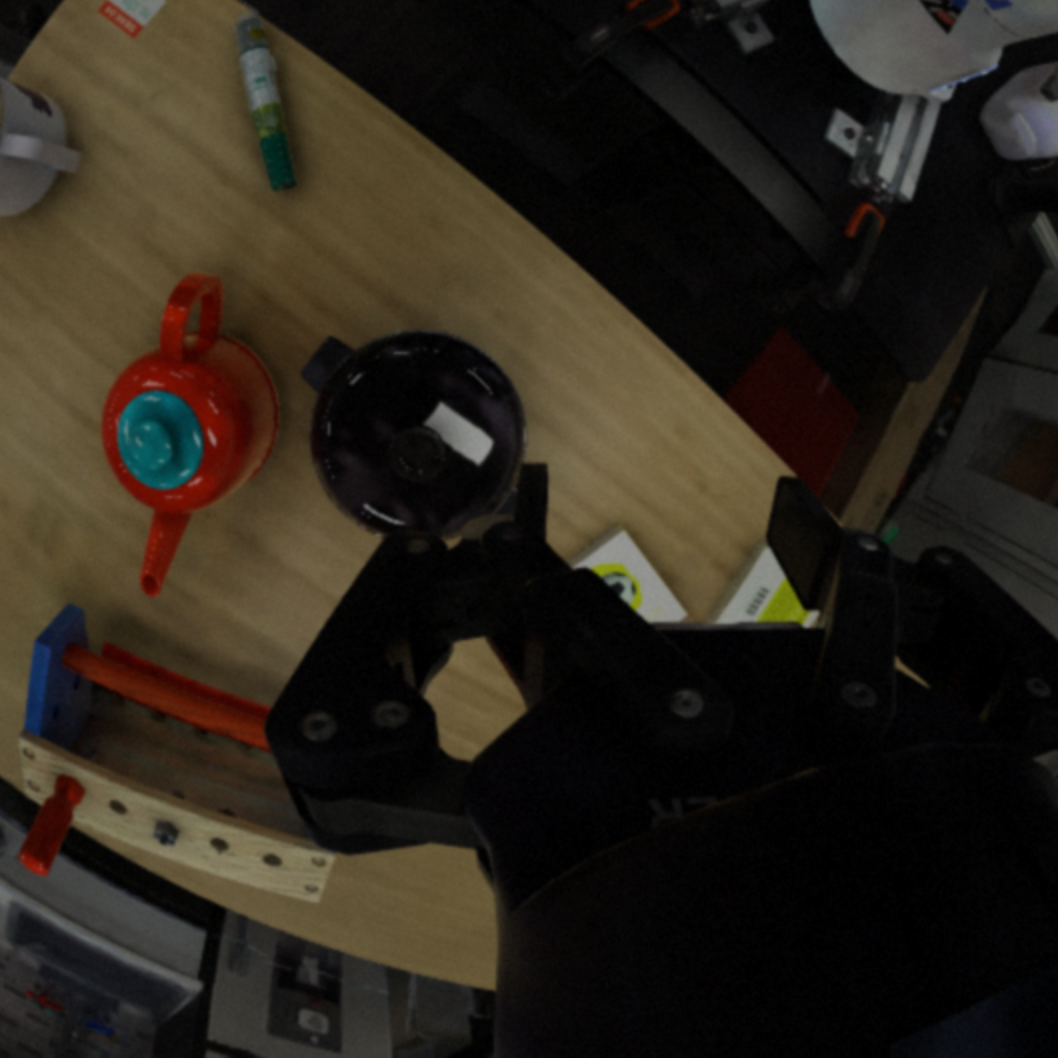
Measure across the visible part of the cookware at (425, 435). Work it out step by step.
Real span: about 12.6 cm
Edges: (310, 435), (528, 435)
Span in pixels = 528 - 310 = 218 px
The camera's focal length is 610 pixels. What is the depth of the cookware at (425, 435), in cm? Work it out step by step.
Distance = focal length * real span / span in pixels = 610 * 12.6 / 218 = 35.3 cm
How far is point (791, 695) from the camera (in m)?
0.086
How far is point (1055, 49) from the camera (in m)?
0.469
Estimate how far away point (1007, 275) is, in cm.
139.7
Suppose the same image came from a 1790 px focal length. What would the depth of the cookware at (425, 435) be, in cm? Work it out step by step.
Distance = focal length * real span / span in pixels = 1790 * 12.6 / 218 = 103.5 cm
